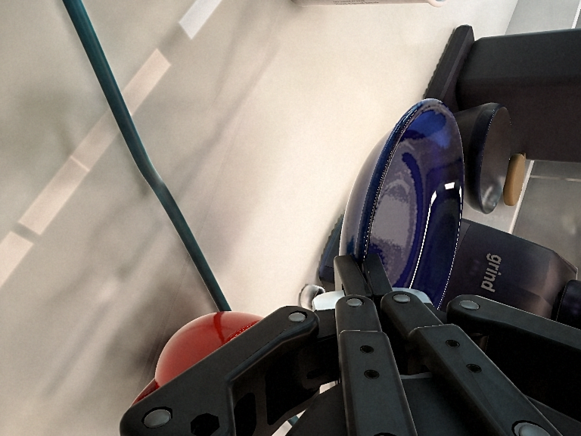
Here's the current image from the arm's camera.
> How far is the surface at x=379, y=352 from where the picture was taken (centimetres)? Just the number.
9.6
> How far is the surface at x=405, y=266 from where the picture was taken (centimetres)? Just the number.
24.9
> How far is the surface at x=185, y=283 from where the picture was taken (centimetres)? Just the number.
29.6
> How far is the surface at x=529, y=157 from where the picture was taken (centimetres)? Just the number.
61.0
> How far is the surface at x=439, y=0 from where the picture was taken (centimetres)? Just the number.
28.9
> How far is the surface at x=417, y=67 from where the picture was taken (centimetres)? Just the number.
53.1
